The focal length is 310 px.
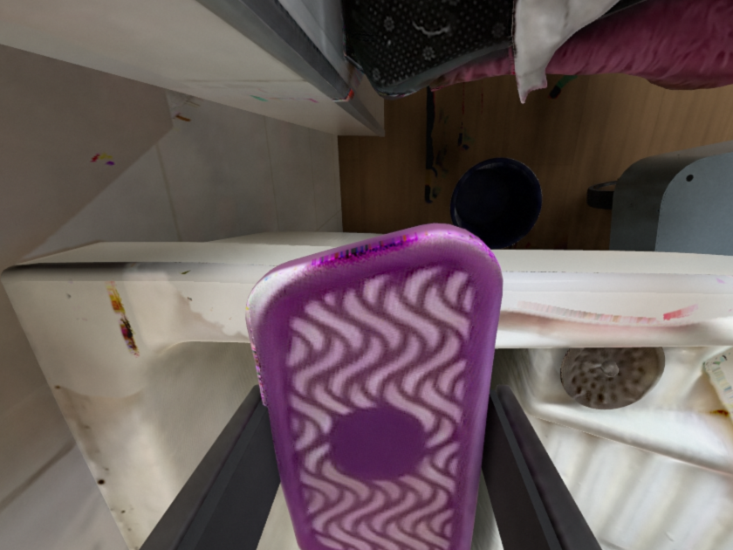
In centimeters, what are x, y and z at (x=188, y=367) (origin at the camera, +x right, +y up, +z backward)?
(-11.7, -6.2, -22.6)

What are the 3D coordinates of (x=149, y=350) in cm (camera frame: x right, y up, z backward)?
(-11.1, -4.0, -17.7)

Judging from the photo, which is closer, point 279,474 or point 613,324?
point 279,474

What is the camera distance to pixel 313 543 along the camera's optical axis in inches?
4.20

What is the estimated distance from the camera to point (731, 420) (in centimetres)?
19.0

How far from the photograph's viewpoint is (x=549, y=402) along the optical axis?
227 mm

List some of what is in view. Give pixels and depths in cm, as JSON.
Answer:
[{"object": "dark blue bucket", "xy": [476, 202], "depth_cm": 89.4}]

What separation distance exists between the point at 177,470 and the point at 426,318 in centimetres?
22.9

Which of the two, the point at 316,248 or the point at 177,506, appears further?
the point at 316,248

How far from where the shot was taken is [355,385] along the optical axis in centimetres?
8.4

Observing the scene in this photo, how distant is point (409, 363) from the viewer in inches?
3.14

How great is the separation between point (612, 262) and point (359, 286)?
0.152m

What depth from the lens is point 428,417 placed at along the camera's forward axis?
8.6cm

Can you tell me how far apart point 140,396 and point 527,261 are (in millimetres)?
226

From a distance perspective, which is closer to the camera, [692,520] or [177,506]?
[177,506]

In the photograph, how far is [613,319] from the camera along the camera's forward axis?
0.138 metres

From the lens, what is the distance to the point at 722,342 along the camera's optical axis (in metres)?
0.138
